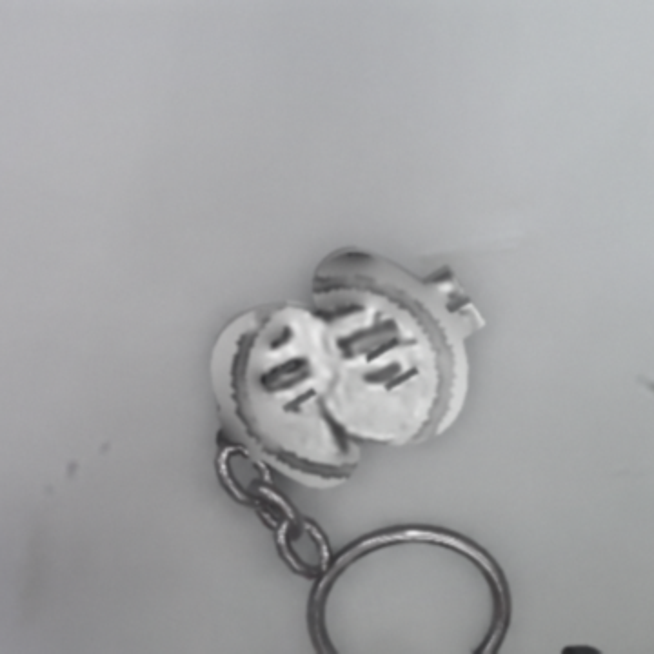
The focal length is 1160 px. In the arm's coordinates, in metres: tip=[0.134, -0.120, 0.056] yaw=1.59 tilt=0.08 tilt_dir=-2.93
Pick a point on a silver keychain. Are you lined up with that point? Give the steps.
Silver keychain: pixel (375, 315)
Spot straight below the gripper: (254, 434)
Error right in the image: about 0.015 m
Error up in the image: about 0.018 m
Image right, in the arm's axes = (cos(yaw), sin(yaw)) = (cos(1.59), sin(1.59)) = (-0.019, 1.000)
Image up, in the arm's axes = (-sin(yaw), cos(yaw)) = (-1.000, -0.019)
Move = error right * image right + error up * image up = 0.015 * (-0.019, 1.000) + 0.018 * (-1.000, -0.019) = (-0.018, 0.015) m
New position = tip + move = (0.134, -0.120) + (-0.018, 0.015) = (0.116, -0.105) m
Length of the move = sqrt((-0.018)^2 + 0.015^2) = 0.023 m
Lined up (within 0.02 m)? 0.023 >= 0.02, so no
